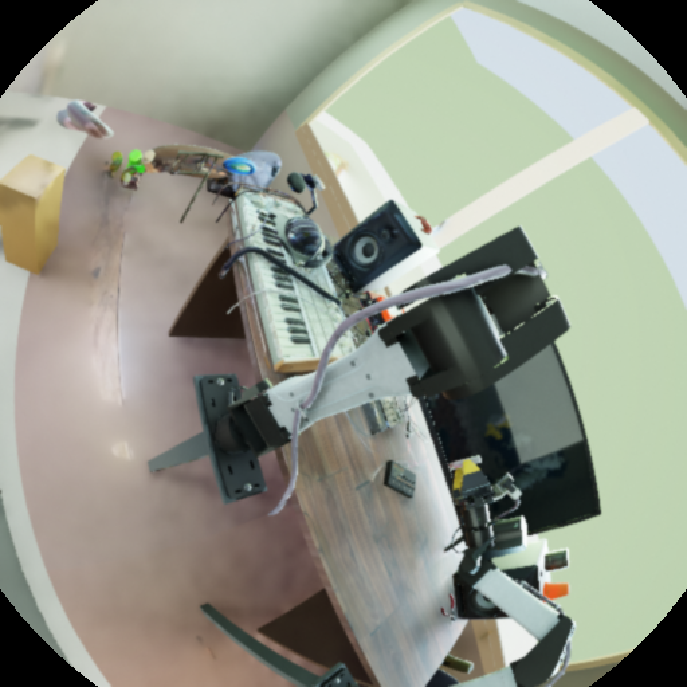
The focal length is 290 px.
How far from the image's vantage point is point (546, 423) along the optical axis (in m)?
0.61

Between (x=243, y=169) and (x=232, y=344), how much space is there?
846mm

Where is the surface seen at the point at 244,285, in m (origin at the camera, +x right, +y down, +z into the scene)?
(-0.217, -0.128, 0.606)

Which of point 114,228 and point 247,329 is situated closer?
point 247,329

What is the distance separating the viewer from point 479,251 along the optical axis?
0.18 m

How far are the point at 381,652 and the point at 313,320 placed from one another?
80.7 centimetres

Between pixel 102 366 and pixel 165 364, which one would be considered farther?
pixel 165 364

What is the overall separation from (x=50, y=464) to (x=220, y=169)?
148.7 centimetres

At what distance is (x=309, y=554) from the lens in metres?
1.16

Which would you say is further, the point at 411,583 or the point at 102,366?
the point at 102,366

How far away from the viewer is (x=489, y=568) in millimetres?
370

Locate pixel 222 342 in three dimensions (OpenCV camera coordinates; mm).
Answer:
(-608, -3, 1372)

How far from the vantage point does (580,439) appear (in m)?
0.55

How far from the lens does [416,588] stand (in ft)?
1.80

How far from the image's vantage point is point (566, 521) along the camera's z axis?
0.53 m

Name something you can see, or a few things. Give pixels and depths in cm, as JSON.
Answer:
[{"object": "black headphones", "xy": [313, 239], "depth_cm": 65.8}, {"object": "black speaker", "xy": [371, 259], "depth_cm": 85.0}, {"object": "small black synth", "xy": [395, 477], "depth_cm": 66.0}, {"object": "white keyboard synth", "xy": [306, 338], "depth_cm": 61.6}]

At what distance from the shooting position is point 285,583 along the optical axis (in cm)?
99.6

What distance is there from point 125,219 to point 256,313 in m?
1.29
